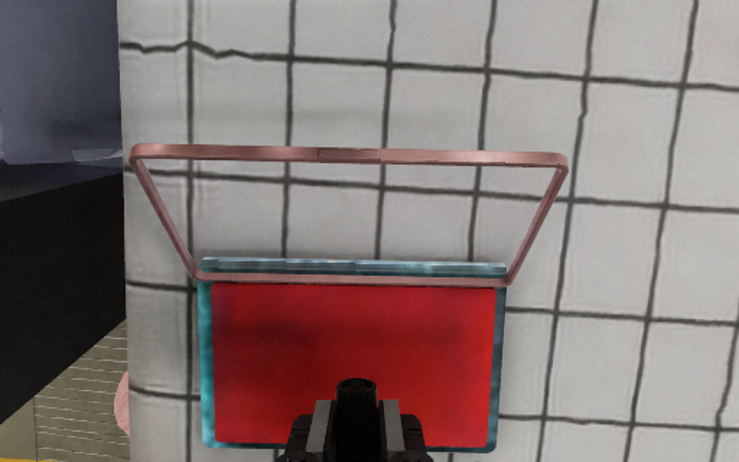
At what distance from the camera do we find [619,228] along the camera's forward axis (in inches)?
9.96

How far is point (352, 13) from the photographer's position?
23.7cm

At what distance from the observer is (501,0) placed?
0.773ft

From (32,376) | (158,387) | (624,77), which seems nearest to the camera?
(624,77)

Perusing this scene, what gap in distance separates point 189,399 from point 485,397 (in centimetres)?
12.6

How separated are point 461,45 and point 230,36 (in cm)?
8.9

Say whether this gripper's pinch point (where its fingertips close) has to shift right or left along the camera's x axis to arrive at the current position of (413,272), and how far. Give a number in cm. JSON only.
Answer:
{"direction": "right", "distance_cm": 2.1}

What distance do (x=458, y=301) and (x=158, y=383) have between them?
132 millimetres

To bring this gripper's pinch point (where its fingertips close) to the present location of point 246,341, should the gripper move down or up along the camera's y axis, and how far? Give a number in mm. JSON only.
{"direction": "up", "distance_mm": 24}

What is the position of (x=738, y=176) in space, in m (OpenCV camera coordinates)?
(0.148, -0.022, 0.249)

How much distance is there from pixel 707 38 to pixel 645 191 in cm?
6.2

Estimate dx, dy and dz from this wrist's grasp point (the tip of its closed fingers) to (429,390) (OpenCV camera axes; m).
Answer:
(0.029, -0.003, 0.048)

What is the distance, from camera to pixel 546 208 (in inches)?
7.65

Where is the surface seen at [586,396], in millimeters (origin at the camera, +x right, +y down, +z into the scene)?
(94, 71, 267)

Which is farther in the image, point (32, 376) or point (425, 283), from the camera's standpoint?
point (32, 376)

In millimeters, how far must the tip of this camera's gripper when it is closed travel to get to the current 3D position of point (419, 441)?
26

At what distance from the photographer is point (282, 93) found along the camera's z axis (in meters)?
0.24

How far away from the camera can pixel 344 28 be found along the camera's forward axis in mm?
238

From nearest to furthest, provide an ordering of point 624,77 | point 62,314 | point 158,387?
point 624,77
point 158,387
point 62,314

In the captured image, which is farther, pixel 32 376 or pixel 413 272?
pixel 32 376

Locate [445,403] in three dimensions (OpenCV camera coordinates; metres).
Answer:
(0.031, 0.072, 0.257)

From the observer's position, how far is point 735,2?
0.24m

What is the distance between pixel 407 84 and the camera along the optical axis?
24.2 centimetres

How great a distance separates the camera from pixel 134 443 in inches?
10.67

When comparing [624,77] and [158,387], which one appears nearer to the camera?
[624,77]

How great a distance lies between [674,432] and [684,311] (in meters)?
0.06

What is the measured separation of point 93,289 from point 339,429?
37.2 centimetres
